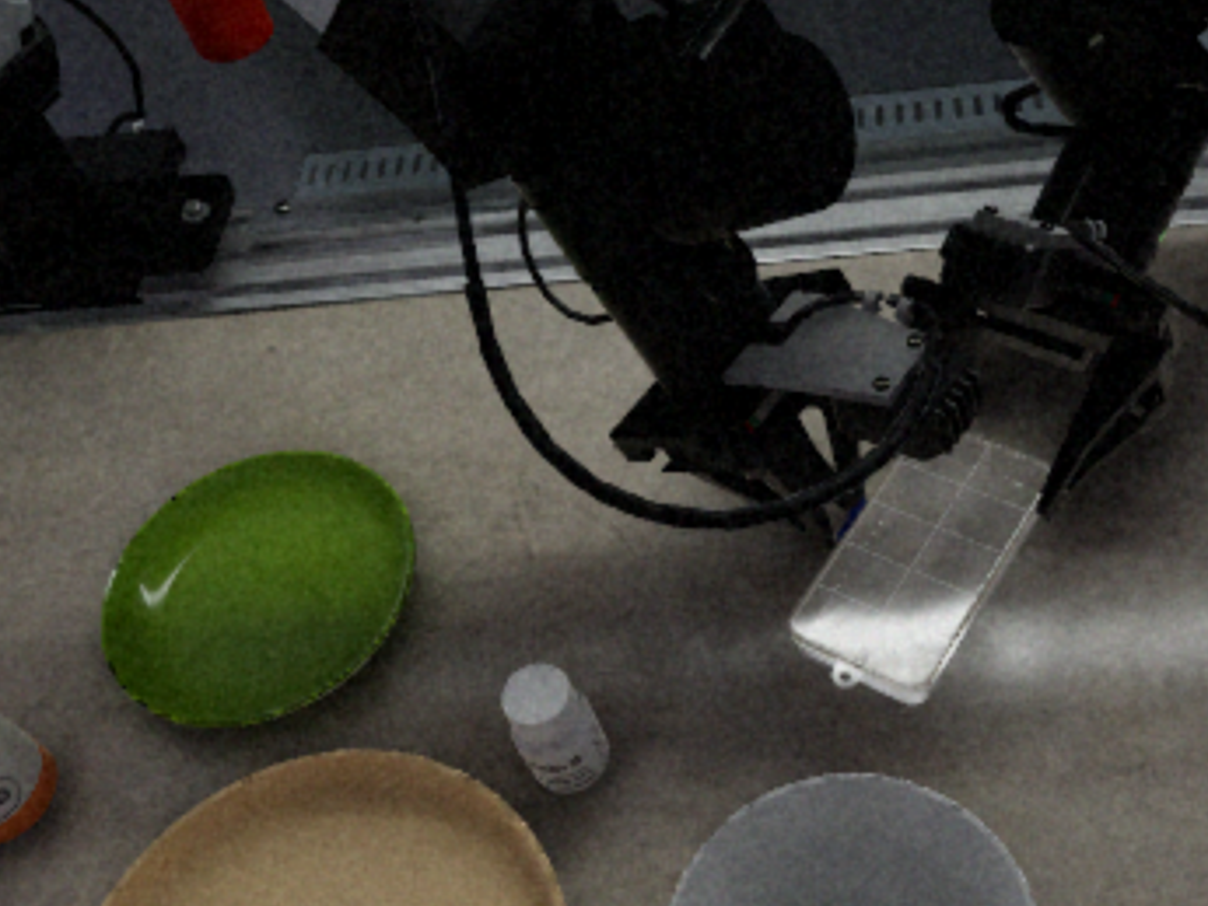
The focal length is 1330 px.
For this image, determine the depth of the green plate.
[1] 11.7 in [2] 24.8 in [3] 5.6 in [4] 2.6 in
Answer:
2
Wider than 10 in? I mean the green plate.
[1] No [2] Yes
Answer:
1
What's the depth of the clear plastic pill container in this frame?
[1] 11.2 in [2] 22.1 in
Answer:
2
